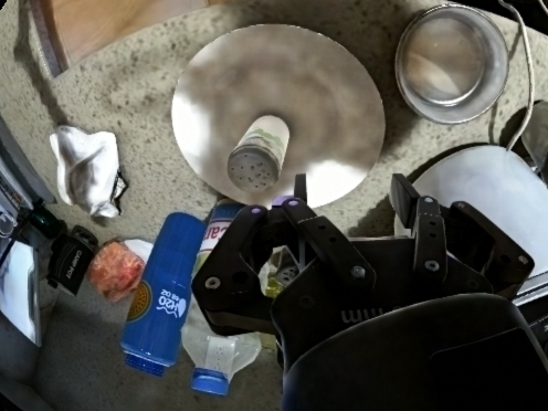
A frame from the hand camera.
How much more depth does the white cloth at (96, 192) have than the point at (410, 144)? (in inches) 3.1 inches
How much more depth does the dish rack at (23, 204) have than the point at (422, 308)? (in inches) 17.3 inches
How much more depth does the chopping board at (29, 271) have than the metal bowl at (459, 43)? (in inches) 8.8 inches
